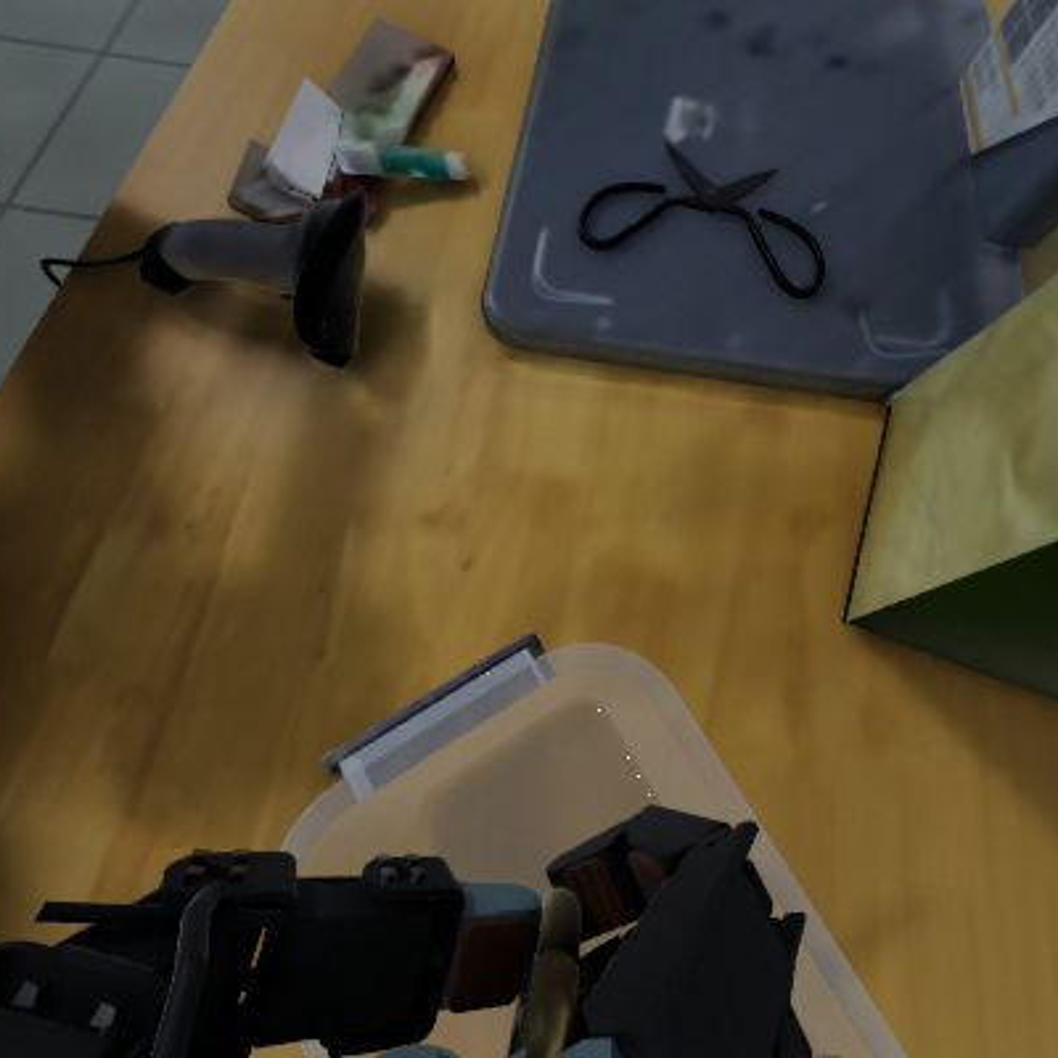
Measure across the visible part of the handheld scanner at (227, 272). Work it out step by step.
True size ≈ 15.6 cm
Opposite edges: (140, 269), (361, 278)
Size in pixels = √((361 - 140)² + (278 - 269)²) = 221 px
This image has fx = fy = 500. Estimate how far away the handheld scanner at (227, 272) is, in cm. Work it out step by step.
Distance = focal length × true size / size in pixels = 500 × 15.6 / 221 = 35.3 cm
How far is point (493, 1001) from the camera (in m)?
0.12
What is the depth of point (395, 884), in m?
0.12
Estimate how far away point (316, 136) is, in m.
0.43
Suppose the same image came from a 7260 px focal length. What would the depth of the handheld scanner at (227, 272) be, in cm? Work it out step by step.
Distance = focal length × true size / size in pixels = 7260 × 15.6 / 221 = 512.5 cm
